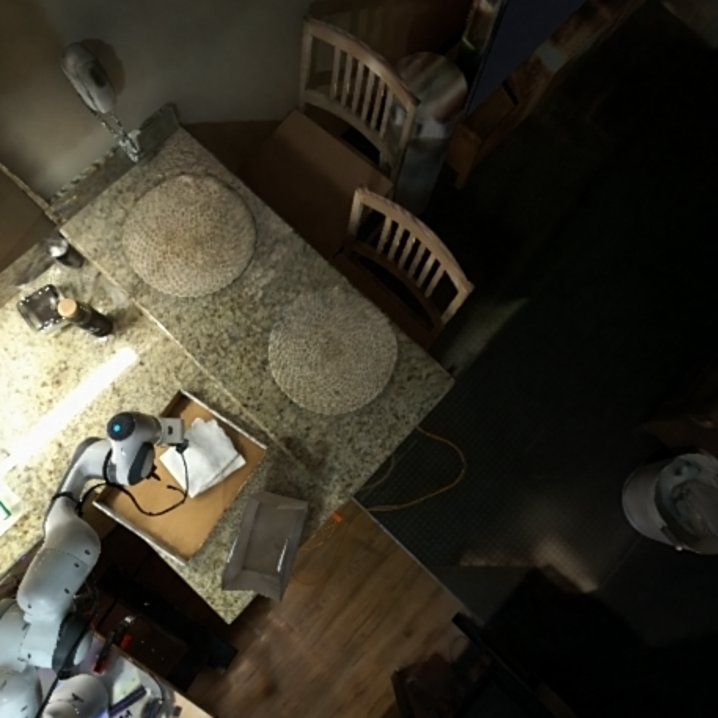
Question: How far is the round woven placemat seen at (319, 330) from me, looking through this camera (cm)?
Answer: 169 centimeters

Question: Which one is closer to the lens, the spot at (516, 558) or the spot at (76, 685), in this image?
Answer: the spot at (76, 685)

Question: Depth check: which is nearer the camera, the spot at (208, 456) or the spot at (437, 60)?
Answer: the spot at (208, 456)

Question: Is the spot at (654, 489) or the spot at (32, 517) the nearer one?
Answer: the spot at (32, 517)

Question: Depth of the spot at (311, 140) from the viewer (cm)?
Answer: 216 centimeters

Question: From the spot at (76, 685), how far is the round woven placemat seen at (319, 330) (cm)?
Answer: 118 centimeters

